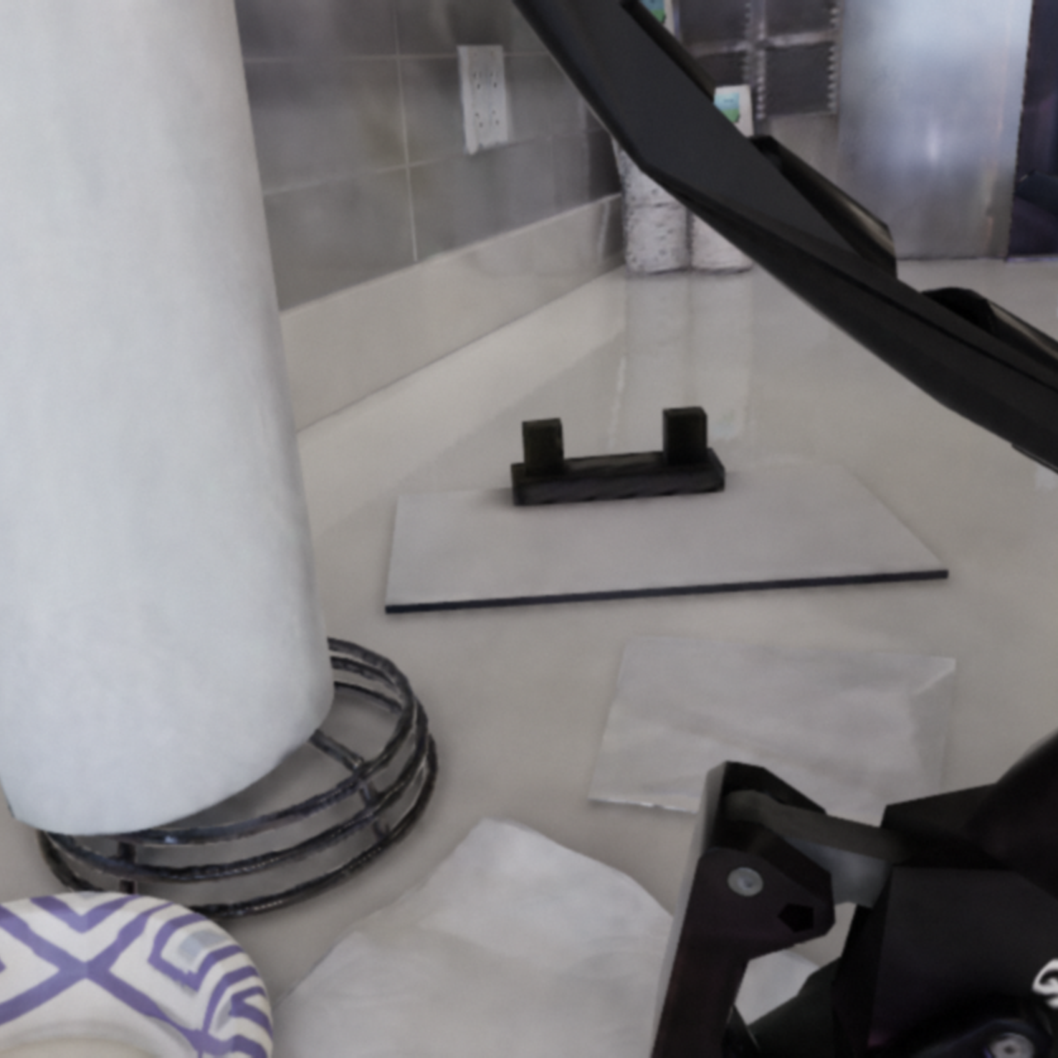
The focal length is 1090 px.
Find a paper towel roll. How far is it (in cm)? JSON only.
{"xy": [71, 295], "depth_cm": 31.8}
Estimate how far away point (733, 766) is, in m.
0.199
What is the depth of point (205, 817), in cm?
44.3
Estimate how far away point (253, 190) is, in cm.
36.2
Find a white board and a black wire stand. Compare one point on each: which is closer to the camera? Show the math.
White board: pixel (541, 549), depth ≈ 65.4 cm
Black wire stand: pixel (222, 872), depth ≈ 37.8 cm
Comparison: 37.8 < 65.4
Answer: black wire stand
